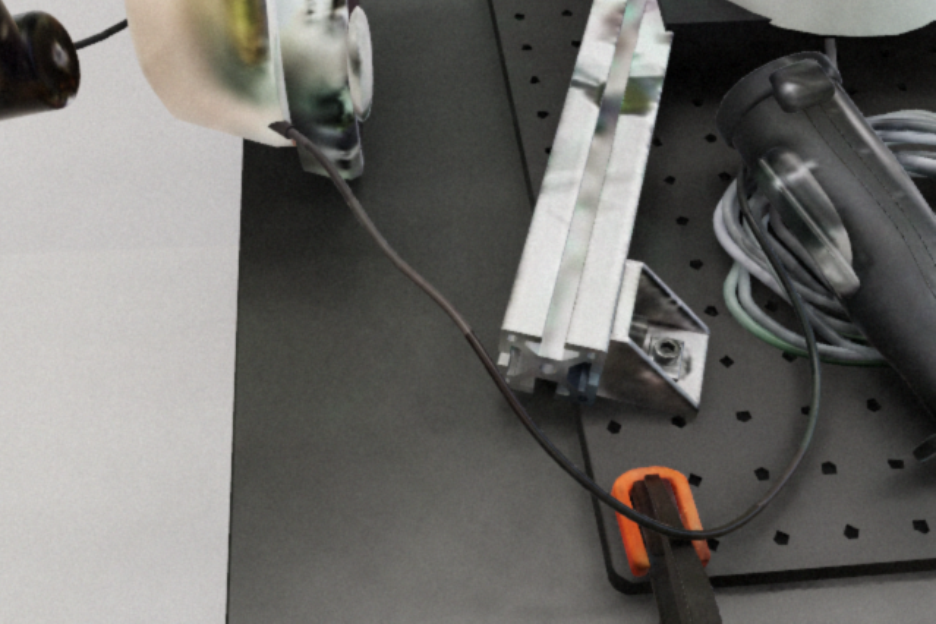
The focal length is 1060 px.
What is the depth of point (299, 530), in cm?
40.6
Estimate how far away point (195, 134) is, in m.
1.616
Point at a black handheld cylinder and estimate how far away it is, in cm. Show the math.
Pixel: (813, 120)
Endpoints: (816, 265), (919, 191)
Apparent span = sqrt((919 - 816)**2 + (265 - 191)**2) = 127 px
Actual span ~ 4.9 cm
Distance = focal length * actual span / apparent span = 1060 * 4.9 / 127 = 40.9 cm
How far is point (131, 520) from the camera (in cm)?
124.2
